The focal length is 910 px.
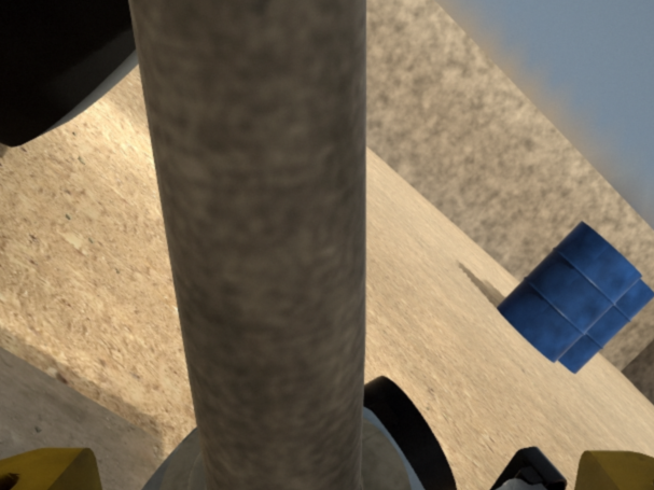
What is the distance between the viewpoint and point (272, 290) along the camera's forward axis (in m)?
0.063

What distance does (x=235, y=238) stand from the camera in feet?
0.198

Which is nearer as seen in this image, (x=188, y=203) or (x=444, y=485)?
(x=188, y=203)

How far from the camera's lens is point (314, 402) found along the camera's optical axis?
7.0 centimetres

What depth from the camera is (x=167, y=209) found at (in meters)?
0.063

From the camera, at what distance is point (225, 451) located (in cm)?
7.6

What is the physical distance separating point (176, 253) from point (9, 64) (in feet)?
4.201

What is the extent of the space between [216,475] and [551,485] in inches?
20.26

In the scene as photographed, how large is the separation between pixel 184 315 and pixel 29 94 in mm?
1303

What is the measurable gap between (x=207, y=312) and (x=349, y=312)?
0.011m

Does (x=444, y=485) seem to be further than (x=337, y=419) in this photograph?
Yes

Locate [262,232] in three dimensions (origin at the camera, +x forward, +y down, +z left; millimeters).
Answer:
(60, -1, 4)

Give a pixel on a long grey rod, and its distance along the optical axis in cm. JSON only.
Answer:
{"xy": [292, 113], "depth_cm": 5.5}

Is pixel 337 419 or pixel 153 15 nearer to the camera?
pixel 153 15

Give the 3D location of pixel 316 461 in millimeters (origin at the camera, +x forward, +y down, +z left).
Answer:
(76, 18, 1)

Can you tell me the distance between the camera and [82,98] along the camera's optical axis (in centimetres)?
128.5

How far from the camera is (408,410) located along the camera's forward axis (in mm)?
336

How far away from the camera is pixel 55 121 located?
4.383 ft
